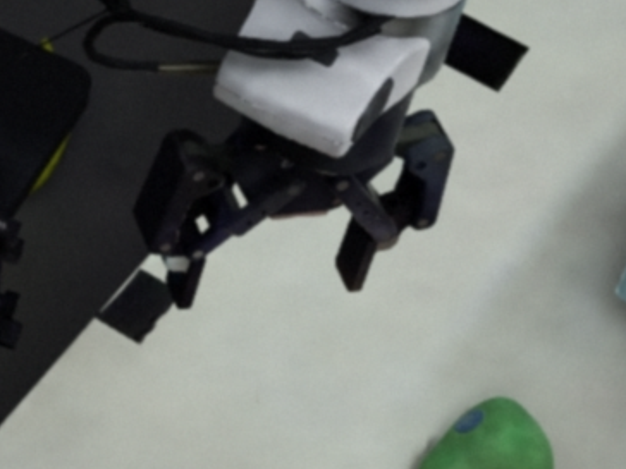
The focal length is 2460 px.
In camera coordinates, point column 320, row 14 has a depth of 1.05 metres.
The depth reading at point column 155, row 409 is 1.52 metres.
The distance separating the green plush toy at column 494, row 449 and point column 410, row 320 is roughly 0.15 metres.
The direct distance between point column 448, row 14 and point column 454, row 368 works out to 0.55 metres.
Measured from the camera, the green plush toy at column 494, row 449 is 1.48 metres away.
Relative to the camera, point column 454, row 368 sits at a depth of 1.58 metres.
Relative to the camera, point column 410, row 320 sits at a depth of 1.59 metres.
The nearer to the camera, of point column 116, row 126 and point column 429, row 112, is point column 429, row 112.
